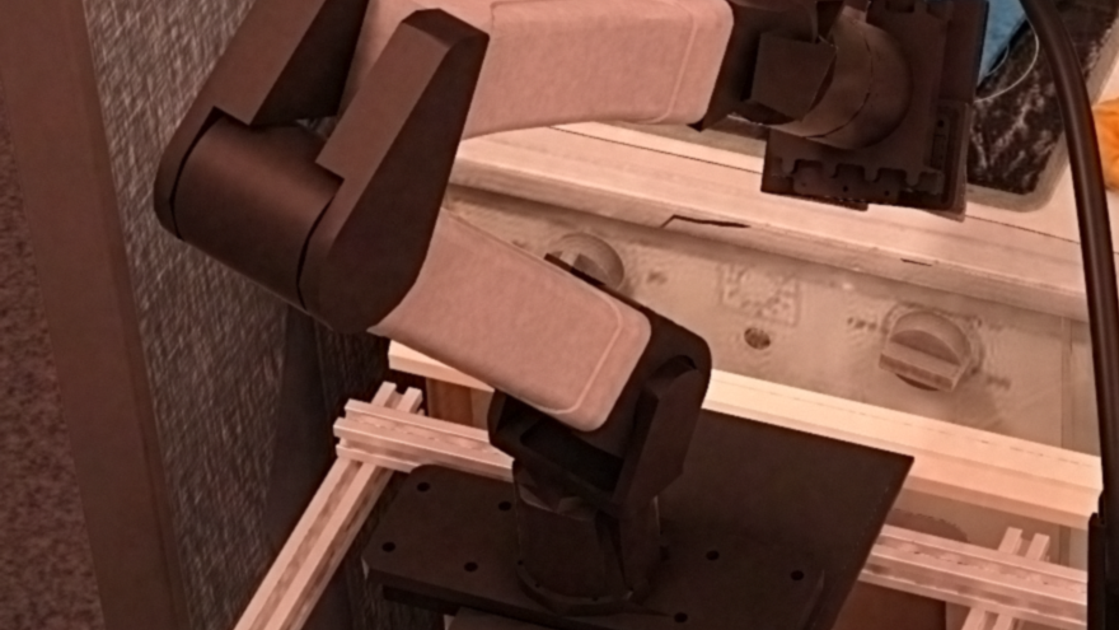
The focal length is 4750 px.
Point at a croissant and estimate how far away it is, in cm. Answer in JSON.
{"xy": [1115, 129], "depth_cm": 231.0}
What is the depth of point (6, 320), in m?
3.24
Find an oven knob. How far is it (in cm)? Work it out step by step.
Location: (936, 344)
Edge pixels: (890, 332), (964, 369)
Apparent size = sqrt((964 - 890)^2 + (369 - 332)^2) = 83 px
True size: about 4.1 cm
Depth = focal length * true size / apparent size = 4750 * 4.1 / 83 = 234.6 cm
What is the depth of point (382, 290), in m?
1.82
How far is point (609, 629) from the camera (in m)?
2.08
